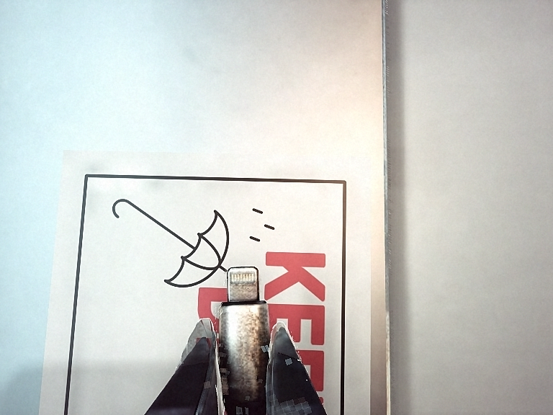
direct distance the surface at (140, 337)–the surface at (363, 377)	6.2 centimeters
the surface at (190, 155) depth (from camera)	15.3 centimeters
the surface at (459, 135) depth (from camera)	17.4 centimeters
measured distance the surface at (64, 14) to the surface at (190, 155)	6.0 centimeters
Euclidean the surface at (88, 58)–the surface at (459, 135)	12.0 centimeters
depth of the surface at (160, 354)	14.5 centimeters
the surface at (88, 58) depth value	15.9 centimeters
